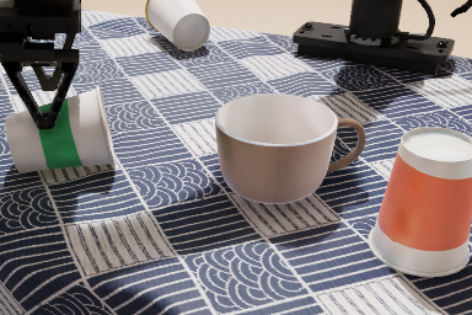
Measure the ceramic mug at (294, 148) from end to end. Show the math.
Actual span ≈ 13.4 cm
Opposite edges: (217, 148), (363, 148)
Span in pixels = 363 − 217 = 146 px
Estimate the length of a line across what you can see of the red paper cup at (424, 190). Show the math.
Actual span ≈ 11.2 cm
Opposite edges: (415, 275), (431, 126)
Span in pixels = √((431 − 415)² + (275 − 126)²) = 150 px
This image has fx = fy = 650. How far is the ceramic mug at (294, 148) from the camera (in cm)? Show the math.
Distance from the camera = focal length × actual span / span in pixels = 650 × 13.4 / 146 = 59.7 cm
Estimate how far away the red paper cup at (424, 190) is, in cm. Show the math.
Distance from the camera = focal length × actual span / span in pixels = 650 × 11.2 / 150 = 48.5 cm
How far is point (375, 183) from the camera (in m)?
0.595
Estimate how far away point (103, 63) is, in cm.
86.5
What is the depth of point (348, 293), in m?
0.468
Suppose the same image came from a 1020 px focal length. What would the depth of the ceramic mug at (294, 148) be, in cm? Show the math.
Distance from the camera = focal length × actual span / span in pixels = 1020 × 13.4 / 146 = 93.6 cm
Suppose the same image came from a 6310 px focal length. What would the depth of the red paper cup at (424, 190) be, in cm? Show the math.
Distance from the camera = focal length × actual span / span in pixels = 6310 × 11.2 / 150 = 471.1 cm
